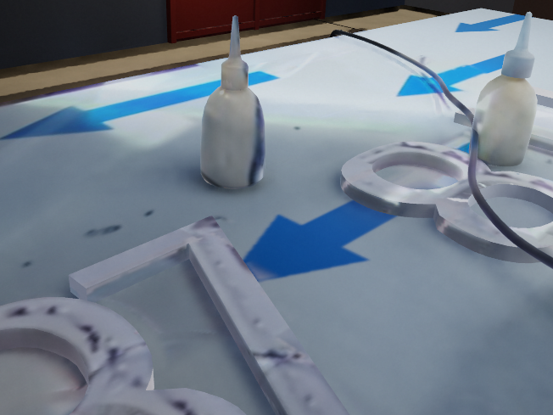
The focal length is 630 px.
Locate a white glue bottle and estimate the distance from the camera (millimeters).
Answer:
(233,140), 377 millimeters

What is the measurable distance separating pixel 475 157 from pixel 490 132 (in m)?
0.04

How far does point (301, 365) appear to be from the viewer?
0.784 ft

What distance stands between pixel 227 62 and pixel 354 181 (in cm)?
10.6

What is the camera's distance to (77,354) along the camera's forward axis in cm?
24.2

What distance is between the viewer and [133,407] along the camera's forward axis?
216mm

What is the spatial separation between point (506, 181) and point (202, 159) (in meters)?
0.20

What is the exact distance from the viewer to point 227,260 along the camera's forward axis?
0.30 m

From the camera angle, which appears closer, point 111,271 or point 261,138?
point 111,271

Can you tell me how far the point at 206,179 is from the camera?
396mm

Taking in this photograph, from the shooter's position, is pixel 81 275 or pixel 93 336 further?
pixel 81 275

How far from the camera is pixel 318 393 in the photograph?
22.6cm

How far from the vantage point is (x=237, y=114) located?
0.37 metres

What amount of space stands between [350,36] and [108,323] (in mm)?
617

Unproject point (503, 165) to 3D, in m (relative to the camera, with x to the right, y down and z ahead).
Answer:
(0.161, -0.030, 0.444)

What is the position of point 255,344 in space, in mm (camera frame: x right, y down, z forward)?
(-8, 54, 249)

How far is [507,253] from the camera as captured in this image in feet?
1.08

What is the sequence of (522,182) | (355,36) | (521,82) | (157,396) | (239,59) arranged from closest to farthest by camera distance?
(157,396) < (239,59) < (522,182) < (521,82) < (355,36)
